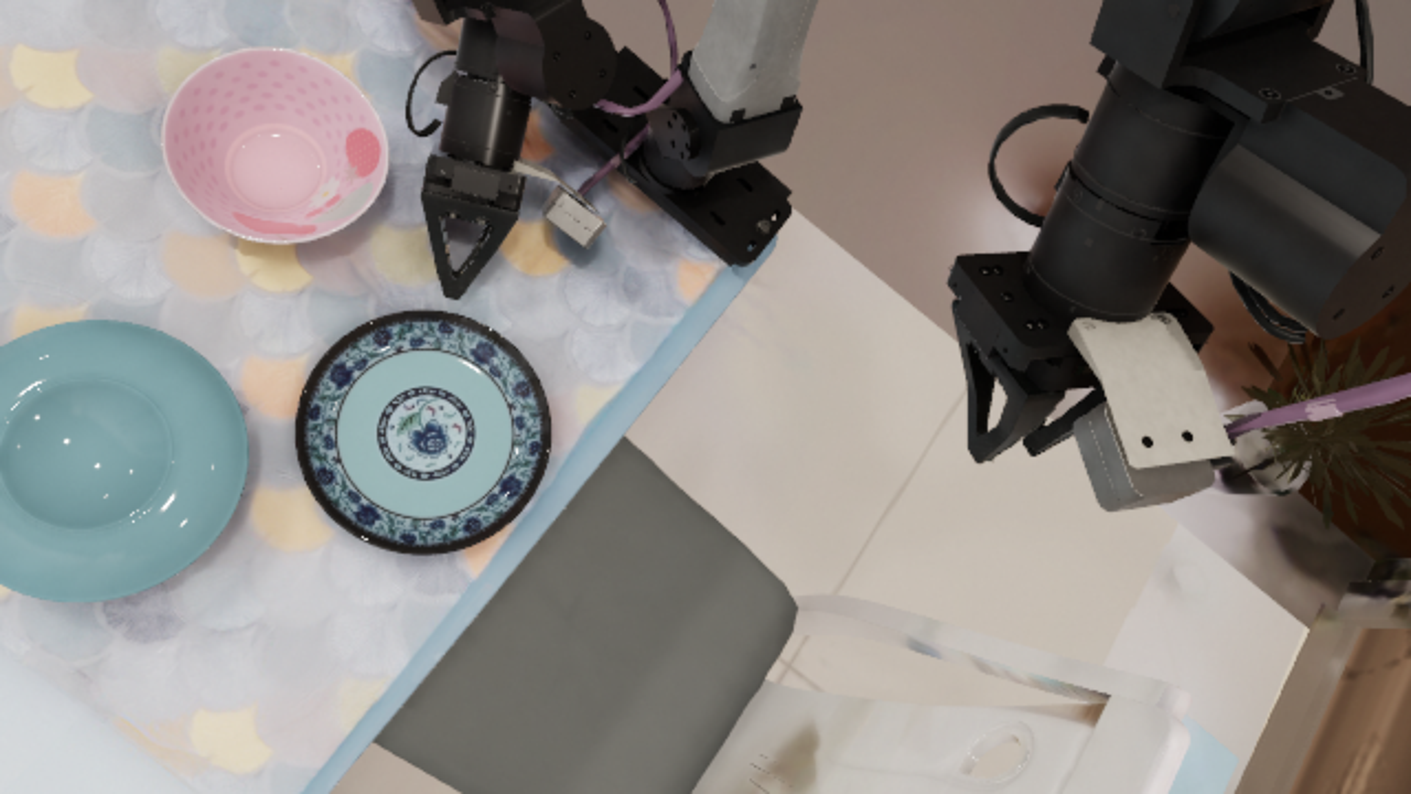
- the blue green floral plate at <402, 387> width: 0.18 m
- the blue green floral plate at <402, 387> range from camera: 0.78 m
- true width of the pink bowl at <322, 168>: 0.15 m
- distance between the pink bowl at <322, 168> and the blue green floral plate at <402, 387>: 0.18 m
